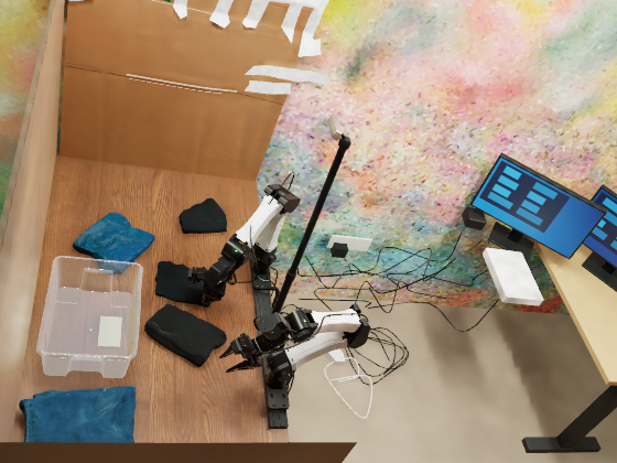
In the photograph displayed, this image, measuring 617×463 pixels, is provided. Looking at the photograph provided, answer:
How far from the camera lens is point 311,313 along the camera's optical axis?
6.578ft

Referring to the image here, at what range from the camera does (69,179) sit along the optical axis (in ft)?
8.69

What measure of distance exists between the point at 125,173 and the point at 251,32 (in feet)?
2.62

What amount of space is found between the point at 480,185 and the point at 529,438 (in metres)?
1.31

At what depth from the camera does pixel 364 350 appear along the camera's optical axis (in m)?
3.46

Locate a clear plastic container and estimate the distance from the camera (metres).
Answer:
(95,294), 2.282 metres

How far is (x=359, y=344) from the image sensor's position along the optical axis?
2.15 m

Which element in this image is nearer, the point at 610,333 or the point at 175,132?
the point at 175,132

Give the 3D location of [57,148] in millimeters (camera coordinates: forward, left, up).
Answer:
(2724, 1007, 335)

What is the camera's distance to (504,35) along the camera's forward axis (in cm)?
261.8

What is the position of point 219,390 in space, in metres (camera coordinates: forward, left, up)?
(2.163, 0.286, -0.515)

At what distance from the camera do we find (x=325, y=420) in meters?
3.09

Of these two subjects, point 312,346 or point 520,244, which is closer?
point 312,346

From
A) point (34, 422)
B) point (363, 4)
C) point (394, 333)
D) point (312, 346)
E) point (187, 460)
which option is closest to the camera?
point (187, 460)

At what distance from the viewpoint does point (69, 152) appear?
2.72 metres

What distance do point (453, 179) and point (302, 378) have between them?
1.21 m

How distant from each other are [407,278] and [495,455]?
3.330 feet

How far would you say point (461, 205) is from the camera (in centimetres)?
328.4

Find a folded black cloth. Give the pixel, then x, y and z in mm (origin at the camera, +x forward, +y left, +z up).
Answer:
(201, 344), at (2222, 355, -375)

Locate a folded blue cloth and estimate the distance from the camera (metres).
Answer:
(96,243), 2.423 metres
